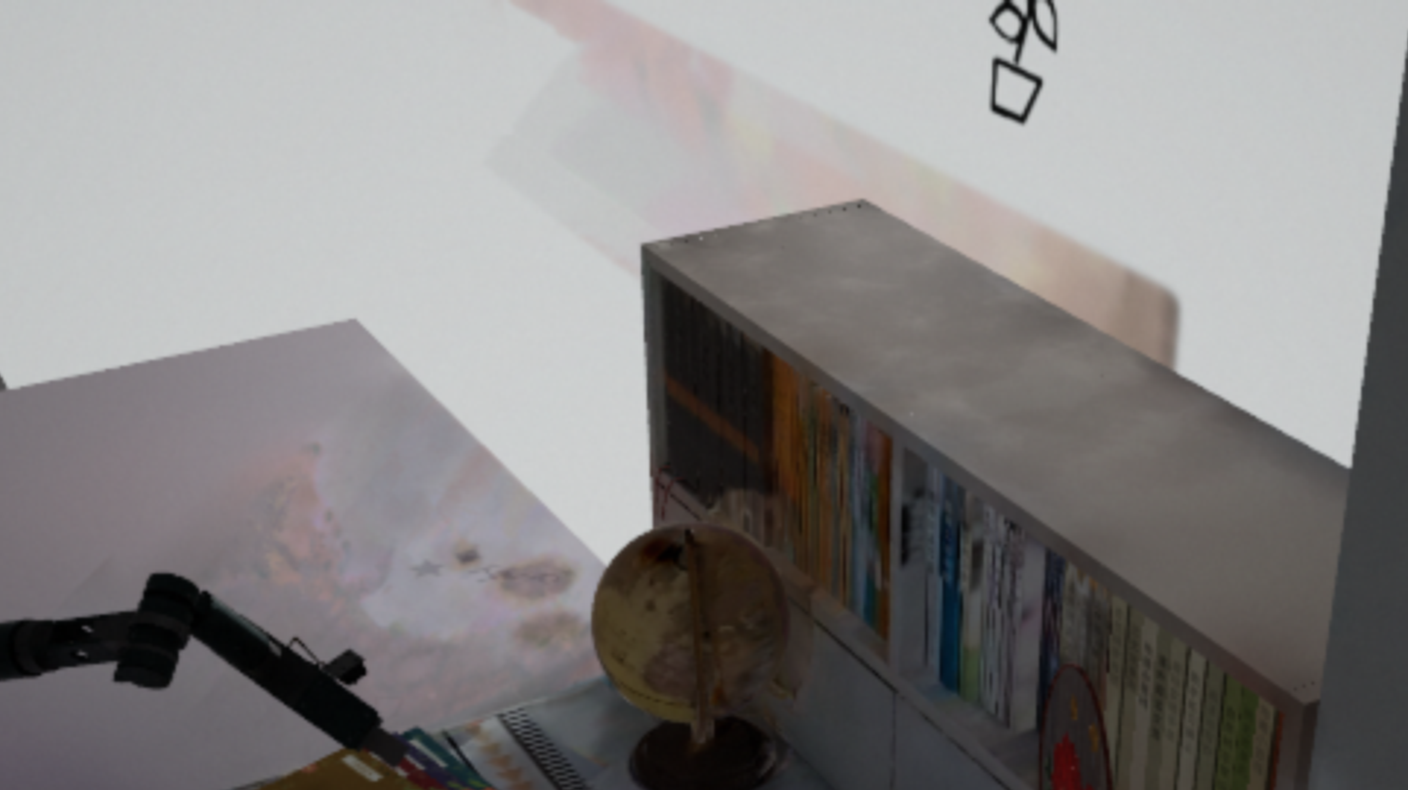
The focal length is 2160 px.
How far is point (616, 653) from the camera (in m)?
2.048
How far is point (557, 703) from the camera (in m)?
2.294
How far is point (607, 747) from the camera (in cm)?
222.7
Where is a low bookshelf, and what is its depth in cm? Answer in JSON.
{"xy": [812, 674], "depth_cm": 213.8}
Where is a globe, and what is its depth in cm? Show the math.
Location: (689, 648)
Edge pixels: (600, 662), (781, 662)
Size in pixels = 781 - 600 = 181 px
Actual size ≈ 17.3 cm
Depth = focal length · actual size / size in pixels = 2160 · 17.3 / 181 = 206.5 cm
